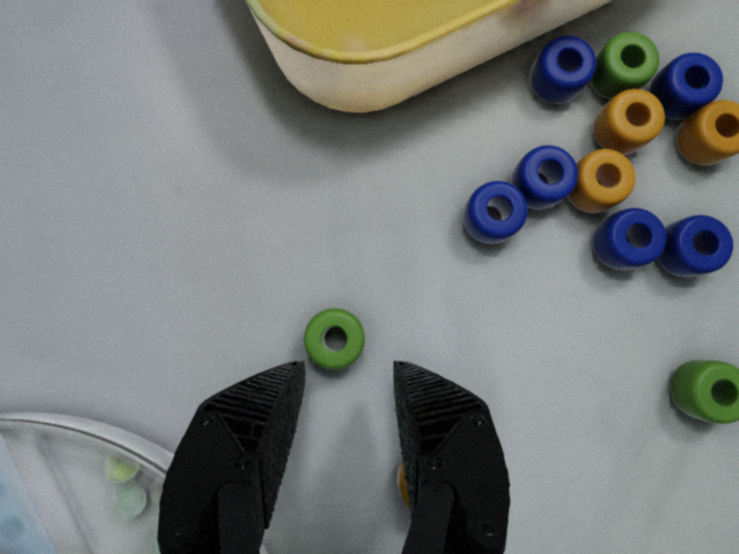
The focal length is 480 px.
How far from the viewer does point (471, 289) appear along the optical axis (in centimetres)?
23.8

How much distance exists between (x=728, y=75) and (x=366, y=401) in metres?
0.251

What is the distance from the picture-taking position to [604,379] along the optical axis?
9.17 inches

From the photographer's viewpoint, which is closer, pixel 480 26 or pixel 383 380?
pixel 480 26

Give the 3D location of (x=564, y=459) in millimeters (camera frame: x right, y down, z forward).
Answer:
(92, 86, 229)

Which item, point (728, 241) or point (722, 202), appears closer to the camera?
point (728, 241)

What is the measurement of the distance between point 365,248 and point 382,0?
0.132 m

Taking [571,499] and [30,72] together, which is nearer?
[571,499]

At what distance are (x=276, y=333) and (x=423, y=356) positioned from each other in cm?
7.2

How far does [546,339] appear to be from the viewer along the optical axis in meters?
0.235

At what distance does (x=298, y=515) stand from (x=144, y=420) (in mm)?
86

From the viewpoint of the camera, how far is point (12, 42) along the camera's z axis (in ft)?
0.827

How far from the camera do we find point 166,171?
244 mm

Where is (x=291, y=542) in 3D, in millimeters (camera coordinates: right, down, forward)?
(-36, 123, 224)

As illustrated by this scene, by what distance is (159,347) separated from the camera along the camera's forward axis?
234 mm

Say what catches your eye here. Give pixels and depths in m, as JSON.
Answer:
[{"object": "orange bead", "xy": [638, 114], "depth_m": 0.236}, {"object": "green bead", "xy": [719, 385], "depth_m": 0.224}, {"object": "blue bead", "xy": [475, 224], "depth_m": 0.223}]

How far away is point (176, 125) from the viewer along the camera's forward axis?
0.247 metres

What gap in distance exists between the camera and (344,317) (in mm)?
216
